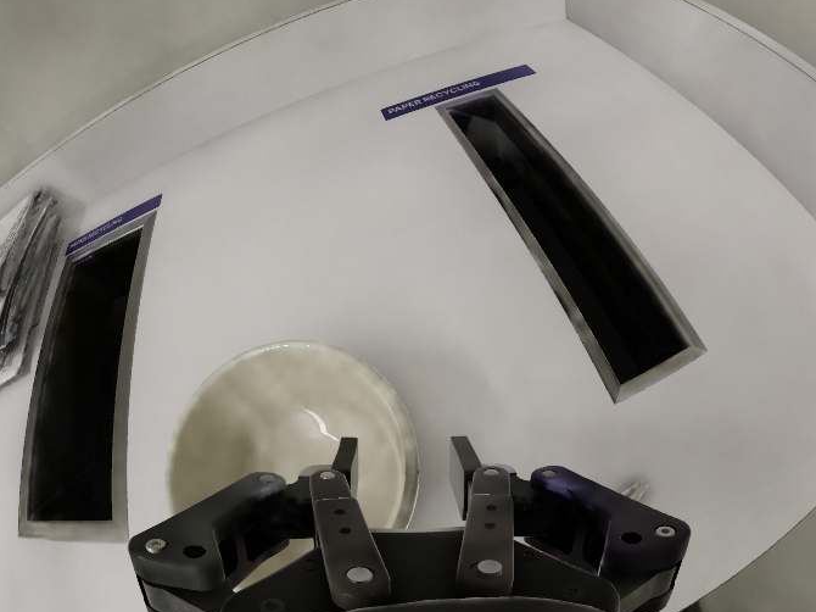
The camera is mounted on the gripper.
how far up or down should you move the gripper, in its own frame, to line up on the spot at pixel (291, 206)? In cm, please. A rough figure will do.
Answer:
The up/down offset of the spot at pixel (291, 206) from the tool axis, in the gripper's frame, is 14 centimeters up.
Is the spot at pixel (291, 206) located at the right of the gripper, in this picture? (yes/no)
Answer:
no
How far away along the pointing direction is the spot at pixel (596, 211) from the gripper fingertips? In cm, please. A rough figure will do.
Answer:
The spot at pixel (596, 211) is 11 centimeters ahead.
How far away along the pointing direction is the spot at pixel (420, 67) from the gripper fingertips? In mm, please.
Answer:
282 millimeters from the fingertips.
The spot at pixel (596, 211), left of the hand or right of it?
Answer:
For the spot at pixel (596, 211), it's right.
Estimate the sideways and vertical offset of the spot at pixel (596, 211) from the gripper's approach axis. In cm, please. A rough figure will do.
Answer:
Move the gripper 15 centimeters right and 13 centimeters up.
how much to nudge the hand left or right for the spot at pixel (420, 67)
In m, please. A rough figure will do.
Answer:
0.03 meters right, approximately.
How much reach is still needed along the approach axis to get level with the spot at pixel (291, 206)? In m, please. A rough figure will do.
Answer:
About 0.19 meters along the axis.
